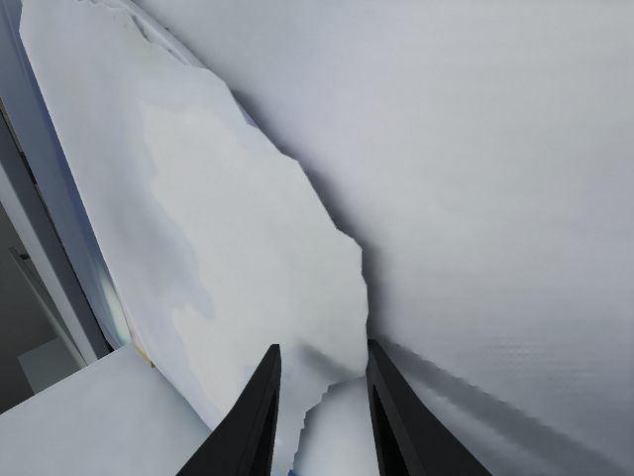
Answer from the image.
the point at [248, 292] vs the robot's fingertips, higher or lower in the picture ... higher
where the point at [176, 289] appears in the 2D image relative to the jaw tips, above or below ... above
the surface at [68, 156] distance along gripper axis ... 15.6 cm
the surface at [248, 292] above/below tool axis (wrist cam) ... 0.6 cm up
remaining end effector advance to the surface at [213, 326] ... 4.8 cm
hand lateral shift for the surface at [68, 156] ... 21.0 cm to the left
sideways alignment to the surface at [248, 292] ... 3.6 cm to the left
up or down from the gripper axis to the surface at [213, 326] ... down
